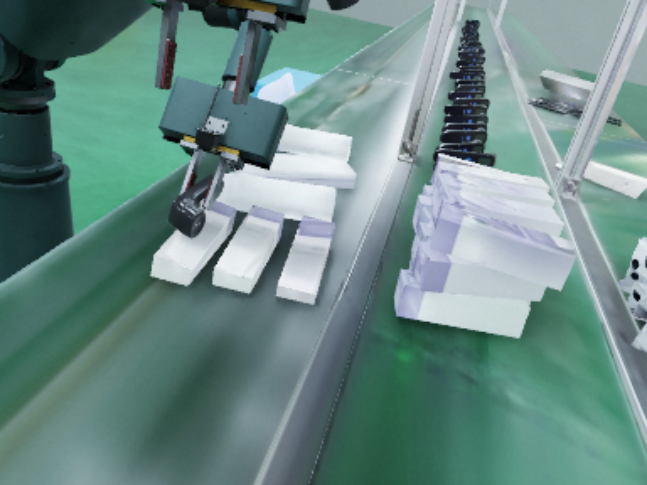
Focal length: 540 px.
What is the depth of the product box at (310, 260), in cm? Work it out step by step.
Physical size ≈ 5.1 cm
Edges: (288, 254), (325, 264)
Size in pixels = √((325 - 288)² + (264 - 254)²) = 38 px
Depth = focal length · physical size / size in pixels = 540 · 5.1 / 38 = 72.5 cm
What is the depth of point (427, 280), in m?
0.662
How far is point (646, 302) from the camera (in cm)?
76.5
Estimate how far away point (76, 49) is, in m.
0.891
